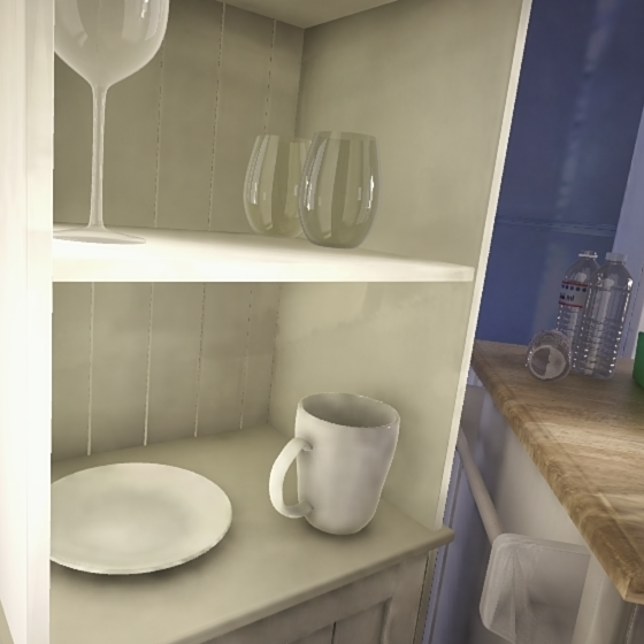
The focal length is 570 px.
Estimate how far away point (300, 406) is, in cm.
51.9
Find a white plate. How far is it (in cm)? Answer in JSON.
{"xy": [197, 513], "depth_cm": 52.1}
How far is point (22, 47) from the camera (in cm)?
26.7
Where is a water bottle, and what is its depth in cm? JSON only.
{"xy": [613, 307], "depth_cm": 87.9}
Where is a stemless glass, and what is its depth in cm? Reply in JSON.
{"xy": [354, 204], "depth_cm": 52.1}
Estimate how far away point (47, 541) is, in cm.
32.2
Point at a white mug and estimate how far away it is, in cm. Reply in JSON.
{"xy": [351, 462], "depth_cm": 48.6}
